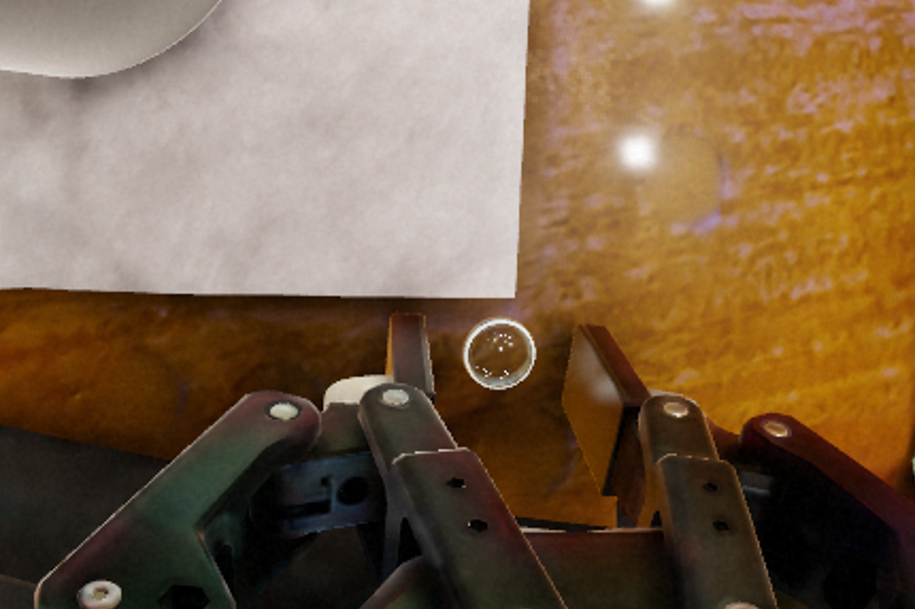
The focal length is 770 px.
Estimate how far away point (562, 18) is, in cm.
16.4
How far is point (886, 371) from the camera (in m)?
0.184
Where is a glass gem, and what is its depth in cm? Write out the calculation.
Pixel: (509, 360)
Endpoints: (472, 378), (525, 326)
Size in the image = sqrt((525 - 472)^2 + (378 - 326)^2) = 74 px
True size ≈ 1.7 cm
Depth = focal length * true size / size in the image = 770 * 1.7 / 74 = 17.7 cm
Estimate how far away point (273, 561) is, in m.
0.121
